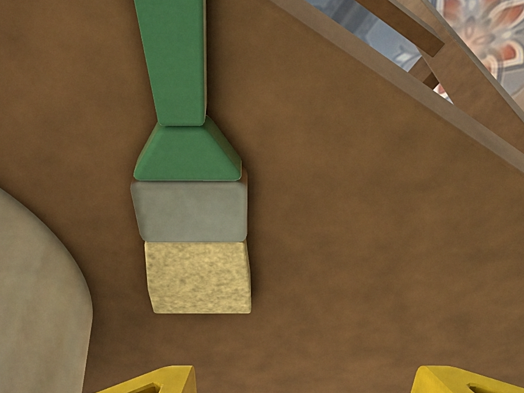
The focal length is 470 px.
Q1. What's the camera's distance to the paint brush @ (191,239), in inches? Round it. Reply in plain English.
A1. Roughly 7 in.

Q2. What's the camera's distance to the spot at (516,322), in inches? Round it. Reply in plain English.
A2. Roughly 9 in.

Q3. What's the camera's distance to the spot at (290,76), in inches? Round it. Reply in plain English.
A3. Roughly 6 in.

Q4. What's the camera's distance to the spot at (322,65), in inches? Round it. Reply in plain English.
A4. Roughly 6 in.

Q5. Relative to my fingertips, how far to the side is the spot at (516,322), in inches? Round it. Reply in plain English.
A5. Should be 5 in right.

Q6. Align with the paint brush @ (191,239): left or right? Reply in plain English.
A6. That's left.

